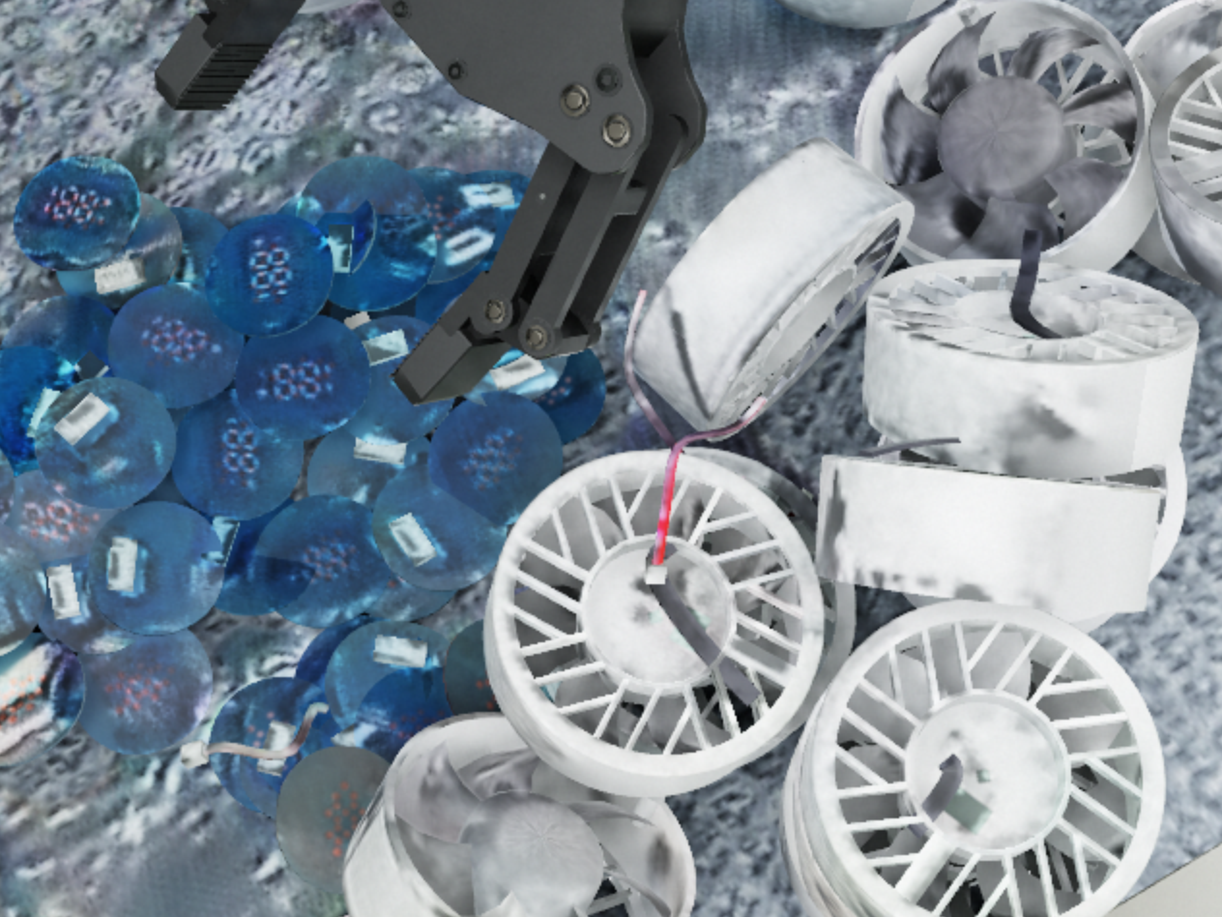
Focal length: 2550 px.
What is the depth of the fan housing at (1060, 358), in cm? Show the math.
Real size ≈ 7.3 cm
Edge pixels: (866, 326), (1190, 380)
Size in pixels = √((1190 - 866)² + (380 - 326)²) = 328 px
Depth = focal length · real size / size in pixels = 2550 · 7.3 / 328 = 56.8 cm
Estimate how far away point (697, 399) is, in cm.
60.3
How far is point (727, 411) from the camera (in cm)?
61.8
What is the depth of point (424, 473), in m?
0.636
